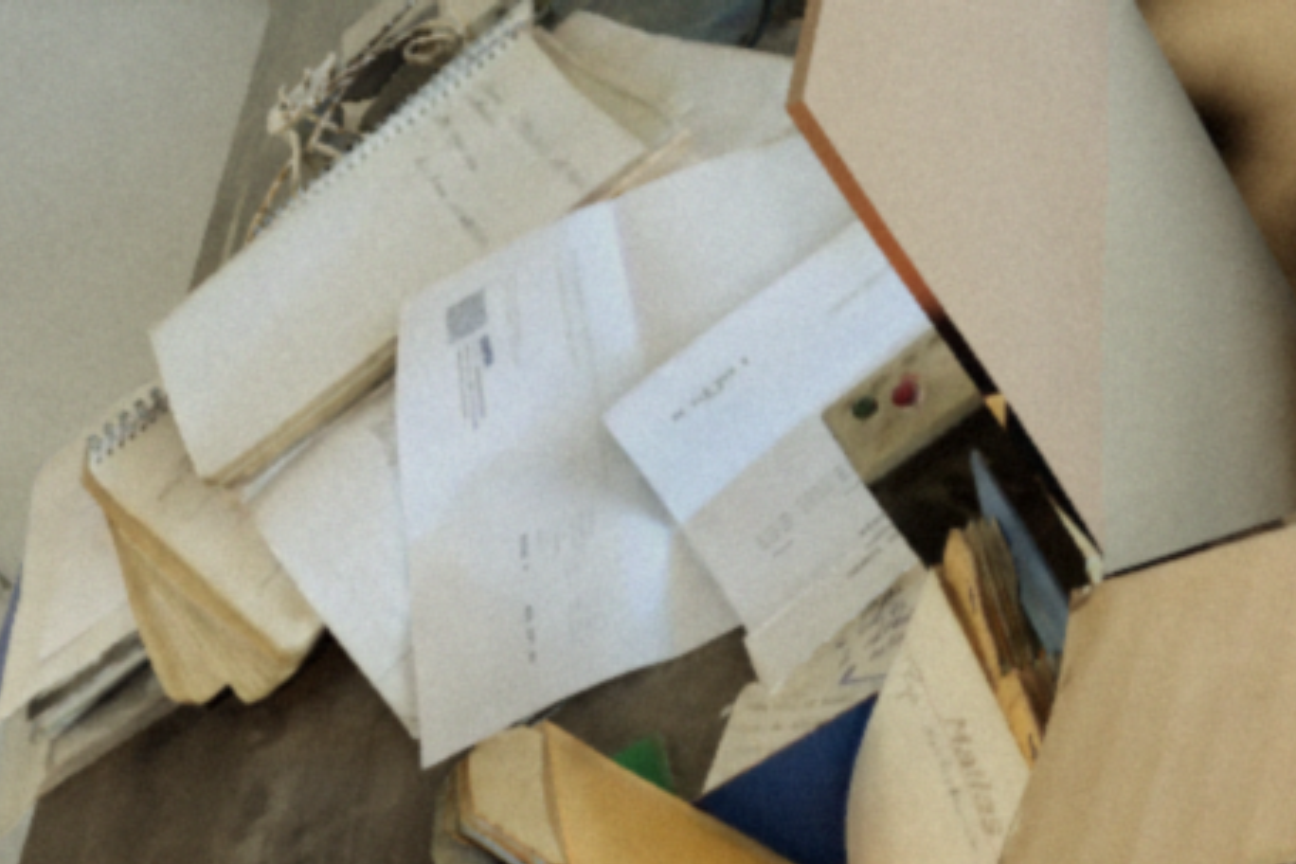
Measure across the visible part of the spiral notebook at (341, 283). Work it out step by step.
Real size ≈ 22.6 cm
Opposite edges: (176, 419), (596, 75)
Size in the image = √((596 − 176)² + (419 − 75)²) = 543 px
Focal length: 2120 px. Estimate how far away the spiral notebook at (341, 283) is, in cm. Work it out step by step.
Depth = focal length × real size / size in the image = 2120 × 22.6 / 543 = 88.2 cm
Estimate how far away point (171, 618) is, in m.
0.818
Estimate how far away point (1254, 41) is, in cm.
51.0
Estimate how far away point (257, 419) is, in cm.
83.0
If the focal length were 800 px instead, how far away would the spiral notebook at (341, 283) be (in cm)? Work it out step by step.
Depth = focal length × real size / size in the image = 800 × 22.6 / 543 = 33.3 cm
